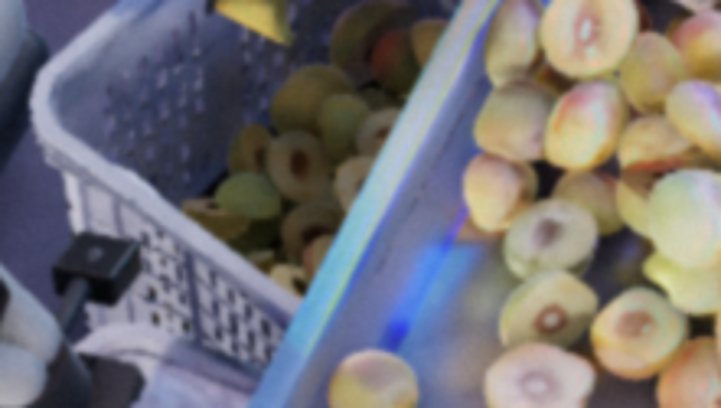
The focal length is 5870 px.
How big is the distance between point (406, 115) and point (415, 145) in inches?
0.87

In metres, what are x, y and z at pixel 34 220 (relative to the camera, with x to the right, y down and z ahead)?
(-0.228, 0.011, 4.106)

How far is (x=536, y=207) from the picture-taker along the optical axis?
3.612 m

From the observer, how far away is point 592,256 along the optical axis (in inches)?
141.26

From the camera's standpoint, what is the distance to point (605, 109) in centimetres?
360.6

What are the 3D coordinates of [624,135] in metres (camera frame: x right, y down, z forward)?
(0.162, -0.042, 3.604)

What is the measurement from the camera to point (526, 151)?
11.892ft

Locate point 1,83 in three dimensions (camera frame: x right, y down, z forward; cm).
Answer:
(-24.7, -8.3, 404.6)

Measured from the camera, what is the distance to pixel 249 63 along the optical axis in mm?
4046

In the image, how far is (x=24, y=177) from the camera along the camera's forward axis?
4125 millimetres

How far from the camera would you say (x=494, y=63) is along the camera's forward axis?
365.9 cm

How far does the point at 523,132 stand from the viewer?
362.3cm

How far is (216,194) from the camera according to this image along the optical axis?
4.010m
